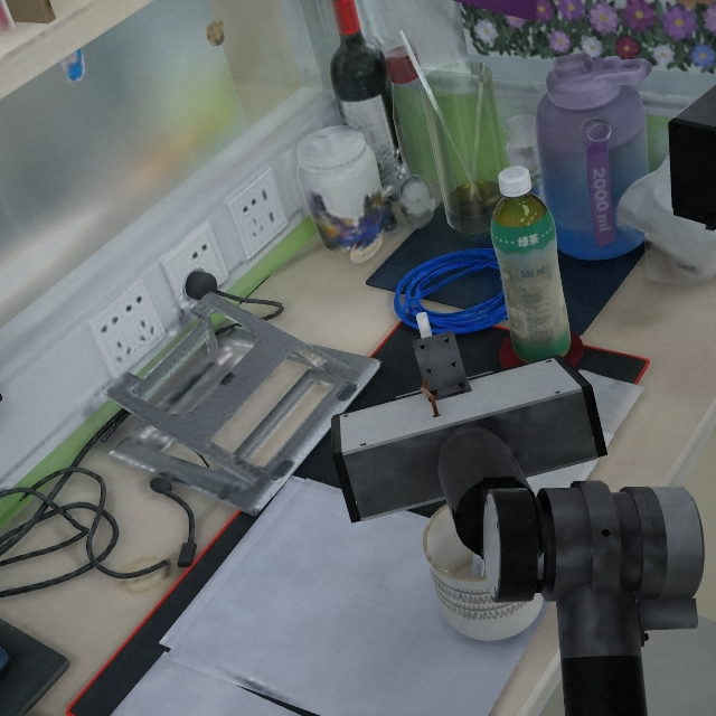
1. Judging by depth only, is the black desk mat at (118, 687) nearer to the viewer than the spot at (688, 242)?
Yep
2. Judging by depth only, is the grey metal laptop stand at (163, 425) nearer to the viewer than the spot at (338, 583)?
Nope
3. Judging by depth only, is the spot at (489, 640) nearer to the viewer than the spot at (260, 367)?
Yep
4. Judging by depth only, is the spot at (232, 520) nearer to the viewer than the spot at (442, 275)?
Yep
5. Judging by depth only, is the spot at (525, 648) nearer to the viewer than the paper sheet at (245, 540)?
Yep
